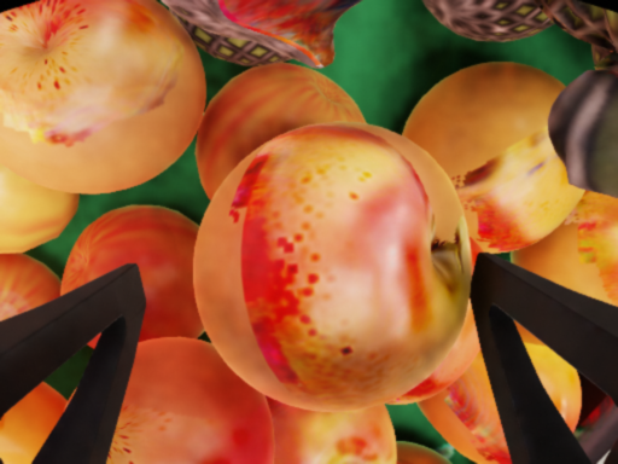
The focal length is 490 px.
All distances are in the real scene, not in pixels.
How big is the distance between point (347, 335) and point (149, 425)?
79 mm

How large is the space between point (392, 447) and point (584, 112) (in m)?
0.163

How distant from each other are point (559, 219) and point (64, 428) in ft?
0.567

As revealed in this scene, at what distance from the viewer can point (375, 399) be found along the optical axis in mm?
123

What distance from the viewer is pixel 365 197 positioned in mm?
108

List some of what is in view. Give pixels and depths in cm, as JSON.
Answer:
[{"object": "orange apple", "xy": [324, 230], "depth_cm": 10.5}]

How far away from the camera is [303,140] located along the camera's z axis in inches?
4.78

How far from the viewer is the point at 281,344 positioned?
0.359 feet

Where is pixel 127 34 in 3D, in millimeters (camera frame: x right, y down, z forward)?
(-58, -63, 157)

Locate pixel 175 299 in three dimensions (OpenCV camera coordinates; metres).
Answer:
(-0.056, 0.028, 0.207)

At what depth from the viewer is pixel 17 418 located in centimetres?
17.3

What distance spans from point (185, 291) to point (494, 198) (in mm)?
129

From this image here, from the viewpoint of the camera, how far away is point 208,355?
174mm

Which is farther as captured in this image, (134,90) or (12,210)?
(12,210)

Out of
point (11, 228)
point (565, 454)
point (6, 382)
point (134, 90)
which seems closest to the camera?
point (6, 382)

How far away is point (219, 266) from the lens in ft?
0.378

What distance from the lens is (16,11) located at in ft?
0.514

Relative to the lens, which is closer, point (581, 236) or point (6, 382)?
point (6, 382)
